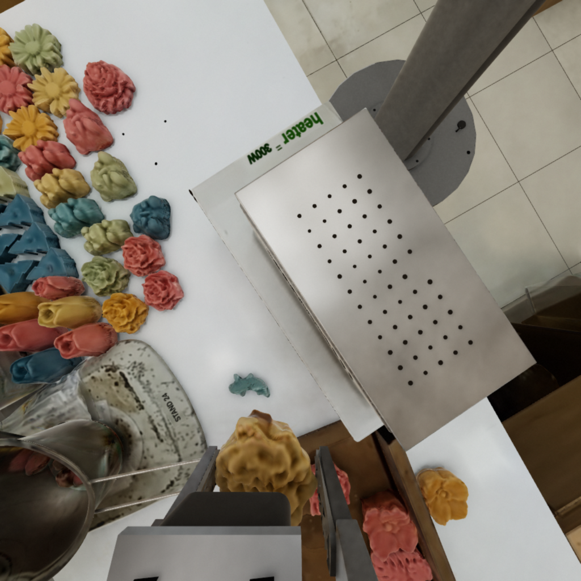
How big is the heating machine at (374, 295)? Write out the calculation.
True size ≈ 24.1 cm
Opposite edges: (270, 138), (456, 417)
Size in the image = √((456 - 270)² + (417 - 138)²) = 335 px
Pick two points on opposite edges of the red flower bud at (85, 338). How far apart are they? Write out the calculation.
True size ≈ 3.8 cm
Opposite edges: (80, 326), (93, 356)
Size in the image = √((93 - 80)² + (356 - 326)²) = 33 px
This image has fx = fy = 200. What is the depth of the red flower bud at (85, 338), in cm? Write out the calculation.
Depth = focal length · true size / size in the image = 200 · 3.8 / 33 = 23.0 cm
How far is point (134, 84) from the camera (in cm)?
26.5
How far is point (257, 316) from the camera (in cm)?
26.2
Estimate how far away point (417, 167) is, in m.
0.705
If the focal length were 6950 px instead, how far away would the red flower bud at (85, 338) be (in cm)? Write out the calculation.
Depth = focal length · true size / size in the image = 6950 · 3.8 / 33 = 800.3 cm
